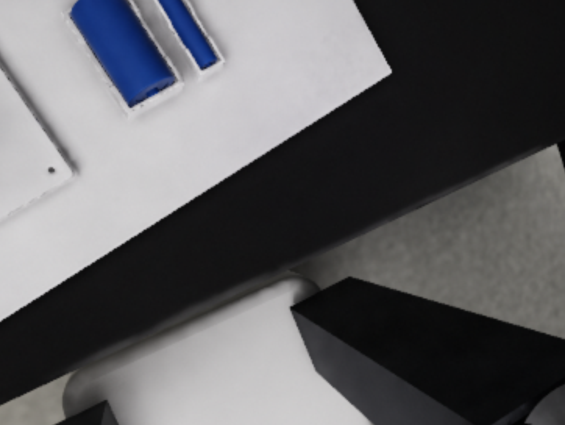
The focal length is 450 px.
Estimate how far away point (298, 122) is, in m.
0.312
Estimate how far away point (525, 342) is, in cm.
45.5
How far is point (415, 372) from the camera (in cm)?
48.1
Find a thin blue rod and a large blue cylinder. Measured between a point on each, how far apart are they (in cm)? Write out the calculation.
Thin blue rod: pixel (174, 11), depth ≈ 27.6 cm
Large blue cylinder: pixel (106, 35), depth ≈ 24.9 cm
Difference in the image plane ≈ 4.0 cm
Depth difference = 27.6 − 24.9 = 2.7 cm
Total distance = √(difference in the image plane² + depth difference²) = √(4.0² + 2.7²) = 4.8 cm
